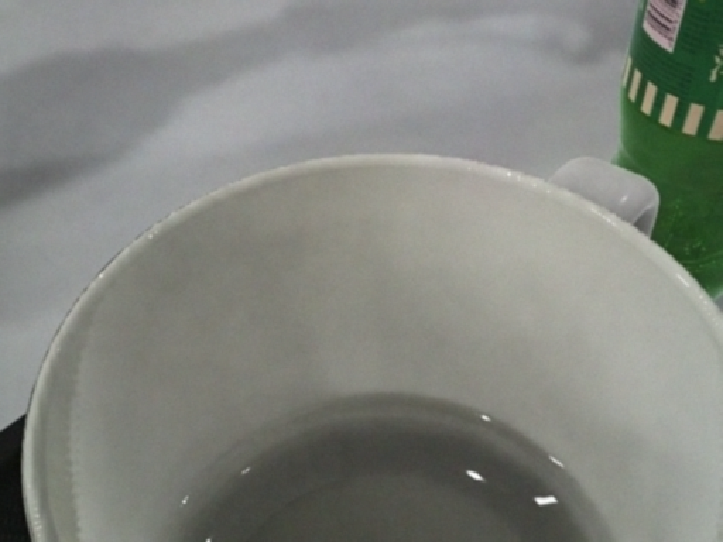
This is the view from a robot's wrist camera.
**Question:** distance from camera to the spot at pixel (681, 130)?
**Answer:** ~0.247 m

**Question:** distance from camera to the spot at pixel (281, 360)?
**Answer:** ~0.148 m

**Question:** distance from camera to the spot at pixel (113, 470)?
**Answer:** ~0.115 m

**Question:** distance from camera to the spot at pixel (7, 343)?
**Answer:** ~0.328 m

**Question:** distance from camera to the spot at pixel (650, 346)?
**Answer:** ~0.111 m

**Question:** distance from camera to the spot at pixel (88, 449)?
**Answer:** ~0.103 m

